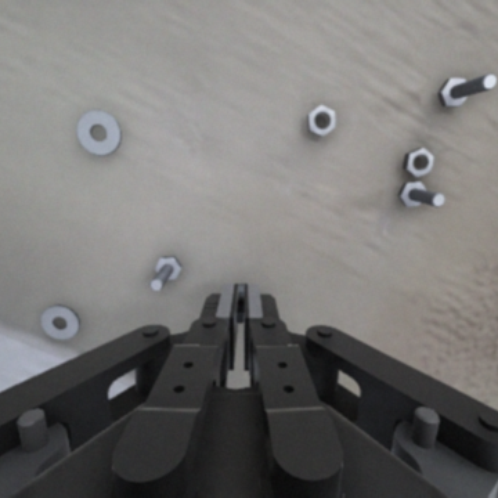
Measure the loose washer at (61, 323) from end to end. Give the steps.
True size ≈ 2.0 cm
Edge pixels: (46, 308), (73, 335)
Apparent size = √((73 − 46)² + (335 − 308)²) = 38 px
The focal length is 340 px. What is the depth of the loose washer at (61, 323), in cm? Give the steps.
Depth = focal length × true size / apparent size = 340 × 2.0 / 38 = 17.9 cm
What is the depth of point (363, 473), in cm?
6.2
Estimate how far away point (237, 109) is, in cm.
15.6
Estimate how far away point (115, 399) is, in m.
0.105
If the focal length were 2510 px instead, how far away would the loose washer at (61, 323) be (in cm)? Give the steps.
Depth = focal length × true size / apparent size = 2510 × 2.0 / 38 = 132.1 cm
